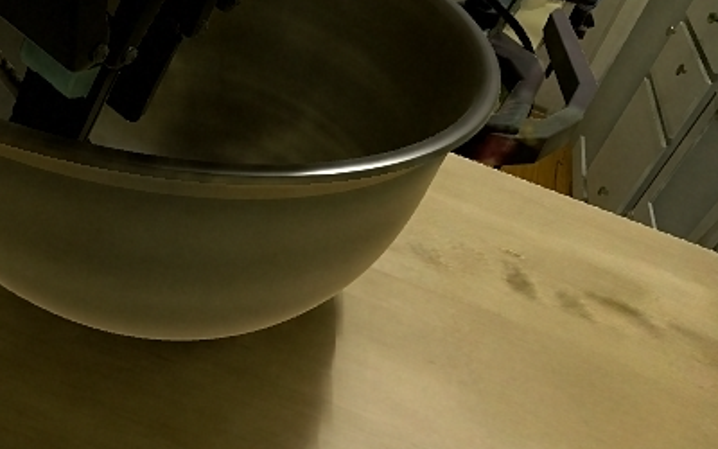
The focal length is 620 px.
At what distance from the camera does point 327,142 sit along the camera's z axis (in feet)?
1.034

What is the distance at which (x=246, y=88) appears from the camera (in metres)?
0.328

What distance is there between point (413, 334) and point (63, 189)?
0.173 meters

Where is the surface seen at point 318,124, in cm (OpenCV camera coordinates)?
(-2.1, -4.8, 31.9)

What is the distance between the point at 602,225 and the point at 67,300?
321 millimetres

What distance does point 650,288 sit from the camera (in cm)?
35.3

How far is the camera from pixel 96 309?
0.176 metres

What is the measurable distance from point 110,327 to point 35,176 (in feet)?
0.218

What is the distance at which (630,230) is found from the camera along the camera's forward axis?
0.397 meters

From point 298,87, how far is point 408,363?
5.95 inches

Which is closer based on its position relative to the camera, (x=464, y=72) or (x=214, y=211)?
(x=214, y=211)

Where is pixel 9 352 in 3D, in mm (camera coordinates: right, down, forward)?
(-126, 46, 215)

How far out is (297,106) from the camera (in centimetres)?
32.4

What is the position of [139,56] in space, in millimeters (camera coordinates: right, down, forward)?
(-75, -56, 217)

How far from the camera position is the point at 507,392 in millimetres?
263

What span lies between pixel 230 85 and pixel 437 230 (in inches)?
5.21

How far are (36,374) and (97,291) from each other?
7.0 cm

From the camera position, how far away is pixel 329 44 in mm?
311

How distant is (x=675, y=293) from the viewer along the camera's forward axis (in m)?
0.356
